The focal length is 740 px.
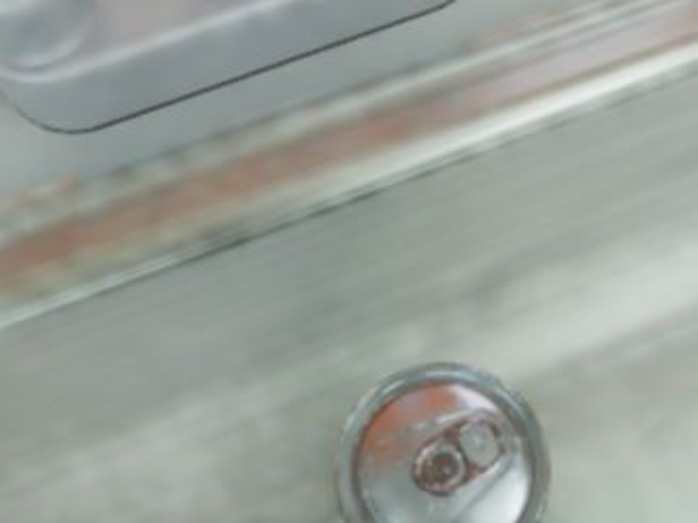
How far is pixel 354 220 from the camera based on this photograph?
217 millimetres

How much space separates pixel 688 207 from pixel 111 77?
209mm

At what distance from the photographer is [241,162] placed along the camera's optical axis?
208 millimetres

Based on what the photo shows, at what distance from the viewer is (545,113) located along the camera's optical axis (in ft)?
0.677

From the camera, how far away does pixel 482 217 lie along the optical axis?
0.795ft

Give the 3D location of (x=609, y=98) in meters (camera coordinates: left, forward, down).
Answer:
(-0.075, 0.209, -0.045)

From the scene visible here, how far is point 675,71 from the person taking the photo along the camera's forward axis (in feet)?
0.685

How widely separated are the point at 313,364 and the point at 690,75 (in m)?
0.160

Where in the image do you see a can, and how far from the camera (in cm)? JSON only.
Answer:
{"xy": [467, 445], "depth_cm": 18.0}

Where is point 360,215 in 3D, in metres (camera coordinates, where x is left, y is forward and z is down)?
(-0.005, 0.216, -0.012)

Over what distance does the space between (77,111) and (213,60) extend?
0.038 metres

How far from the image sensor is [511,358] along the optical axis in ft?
0.943

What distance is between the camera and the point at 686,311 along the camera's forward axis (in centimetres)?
28.8

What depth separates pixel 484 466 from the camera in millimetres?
176

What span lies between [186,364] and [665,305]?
18.7 centimetres
